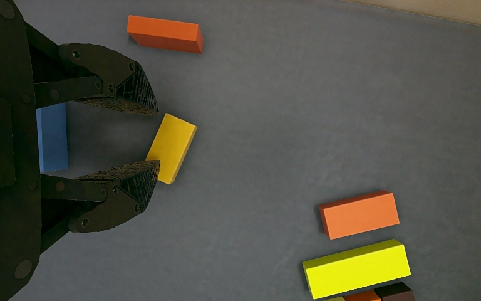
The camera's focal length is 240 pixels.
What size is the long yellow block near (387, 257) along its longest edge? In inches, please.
3.6 inches
